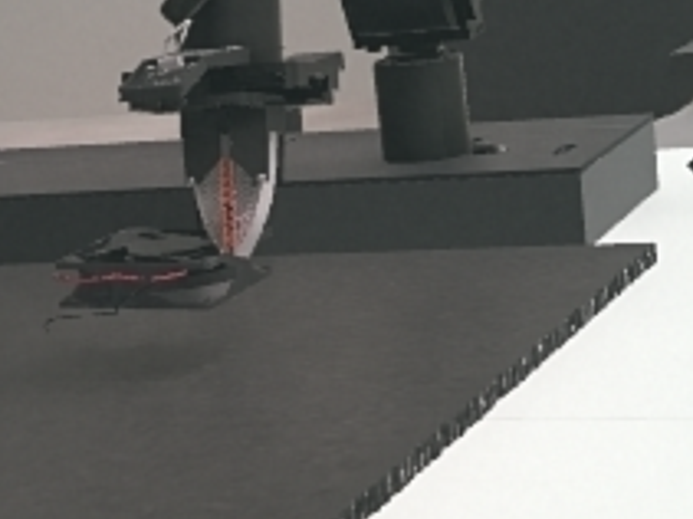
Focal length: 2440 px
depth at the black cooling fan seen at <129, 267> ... 1.3 m
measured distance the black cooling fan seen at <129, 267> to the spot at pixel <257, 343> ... 0.1 m
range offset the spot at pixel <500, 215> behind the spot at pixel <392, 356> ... 0.3 m
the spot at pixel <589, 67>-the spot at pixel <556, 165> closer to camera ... the spot at pixel <556, 165>
